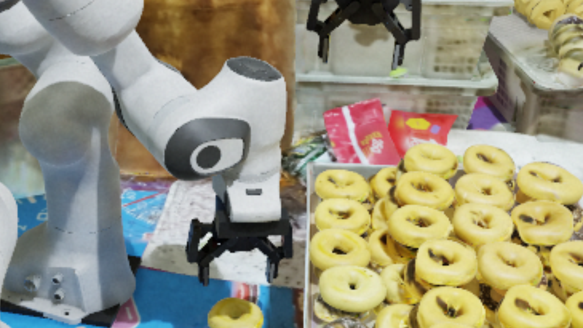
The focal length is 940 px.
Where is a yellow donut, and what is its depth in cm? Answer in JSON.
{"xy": [371, 282], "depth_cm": 115.3}
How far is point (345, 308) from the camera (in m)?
1.130
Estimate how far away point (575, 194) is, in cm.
122.8
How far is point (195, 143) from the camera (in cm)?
108.5
